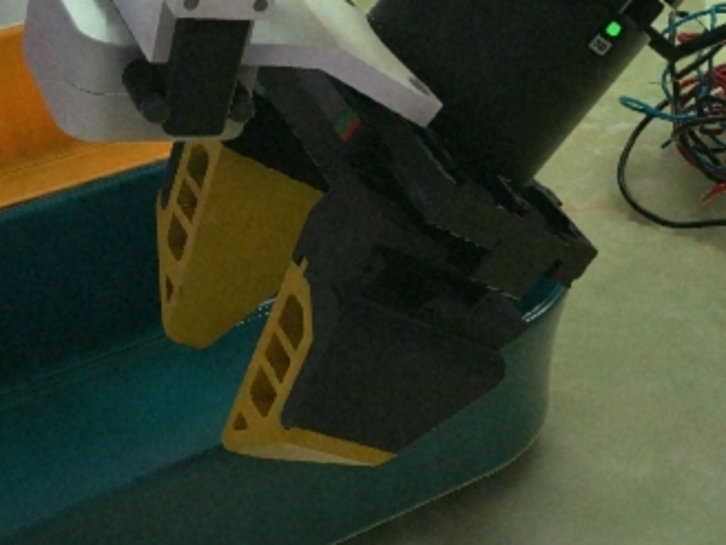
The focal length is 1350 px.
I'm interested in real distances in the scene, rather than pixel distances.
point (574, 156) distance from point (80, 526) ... 12.9 inches
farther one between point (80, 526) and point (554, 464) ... point (554, 464)
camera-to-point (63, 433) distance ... 18.6 inches
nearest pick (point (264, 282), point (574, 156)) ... point (264, 282)
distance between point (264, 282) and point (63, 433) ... 5.3 inches
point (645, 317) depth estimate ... 19.6 inches
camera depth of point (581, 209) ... 22.3 inches
